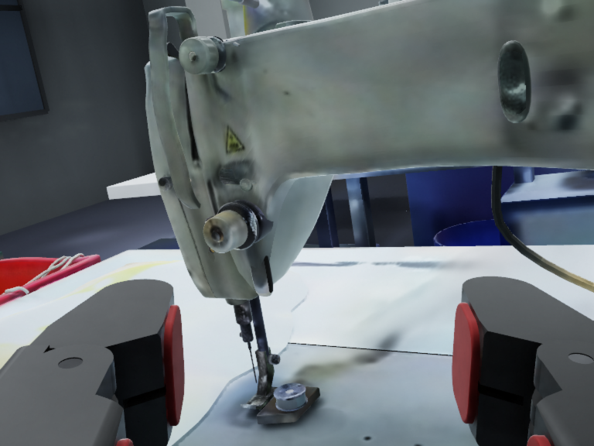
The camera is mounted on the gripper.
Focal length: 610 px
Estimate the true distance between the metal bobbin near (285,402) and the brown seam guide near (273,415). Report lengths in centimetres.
~1.1 centimetres

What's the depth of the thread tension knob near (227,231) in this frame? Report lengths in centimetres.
~30.8 centimetres

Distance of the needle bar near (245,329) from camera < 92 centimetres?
yes

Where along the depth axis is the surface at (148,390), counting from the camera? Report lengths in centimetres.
~17.9 centimetres

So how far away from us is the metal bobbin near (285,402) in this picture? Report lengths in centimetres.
~38.0 centimetres

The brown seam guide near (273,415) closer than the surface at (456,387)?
no

